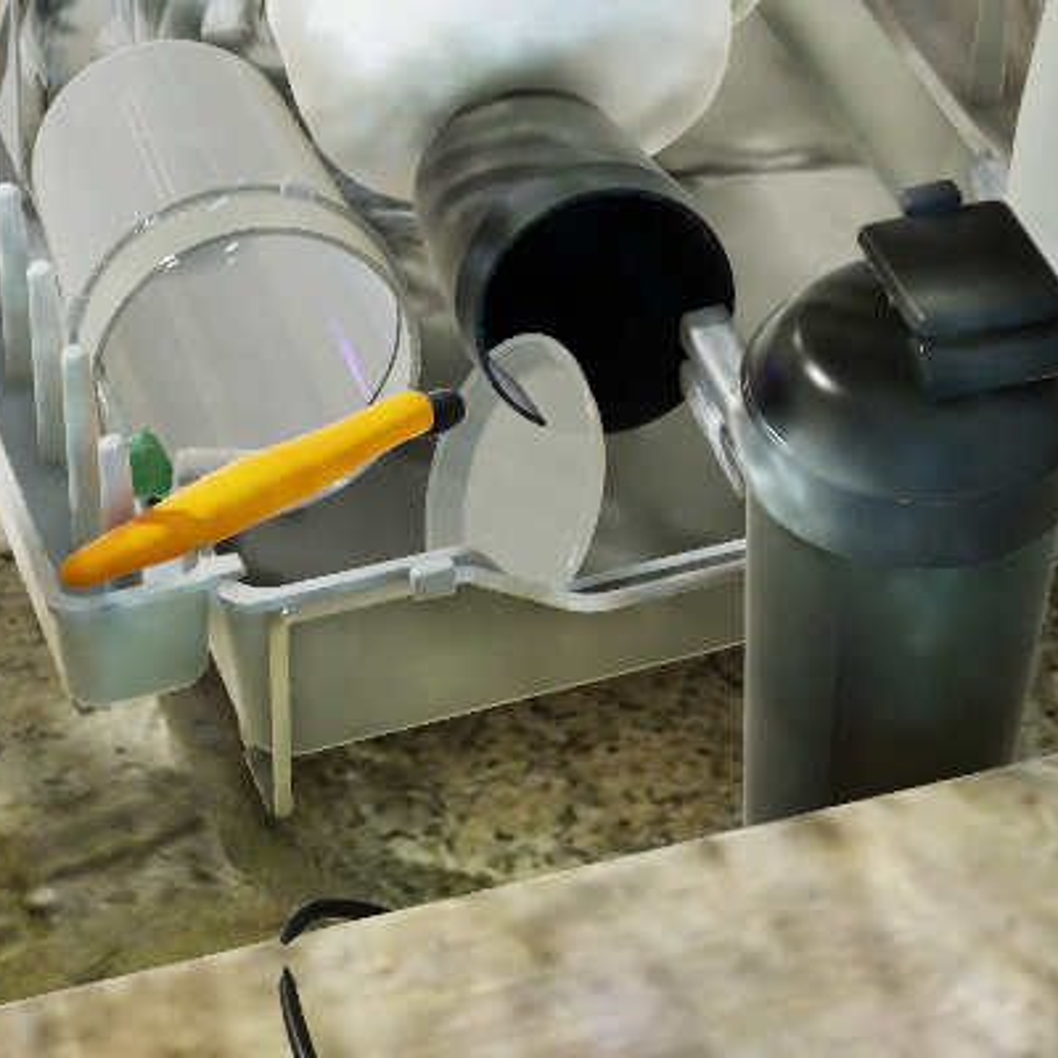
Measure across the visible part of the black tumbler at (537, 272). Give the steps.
Actual size: about 7.9 cm
Endpoints: (452, 315), (692, 195)
Size in pixels = sqrt((692 - 452)^2 + (315 - 195)^2) = 268 px
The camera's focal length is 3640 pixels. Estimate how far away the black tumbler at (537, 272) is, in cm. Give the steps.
Depth = focal length * actual size / size in pixels = 3640 * 7.9 / 268 = 107.3 cm
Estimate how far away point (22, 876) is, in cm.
103.0
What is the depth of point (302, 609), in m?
0.990
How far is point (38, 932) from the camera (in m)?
1.015
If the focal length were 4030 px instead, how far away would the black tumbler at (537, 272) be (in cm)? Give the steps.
Depth = focal length * actual size / size in pixels = 4030 * 7.9 / 268 = 118.8 cm
